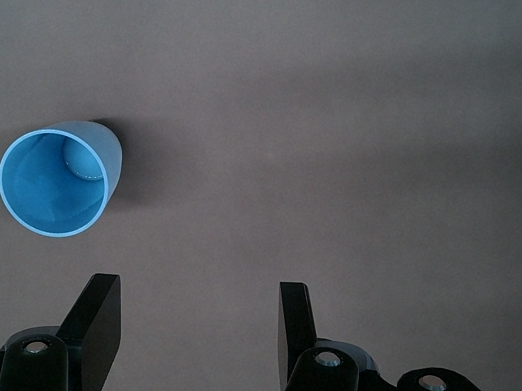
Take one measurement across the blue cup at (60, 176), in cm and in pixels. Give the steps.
True span ≈ 8.2 cm
Endpoints: (60, 122), (60, 237)
Span in pixels = 237 − 122 = 115 px
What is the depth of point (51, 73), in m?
0.502
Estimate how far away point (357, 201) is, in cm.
51.1
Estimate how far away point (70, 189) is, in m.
0.495
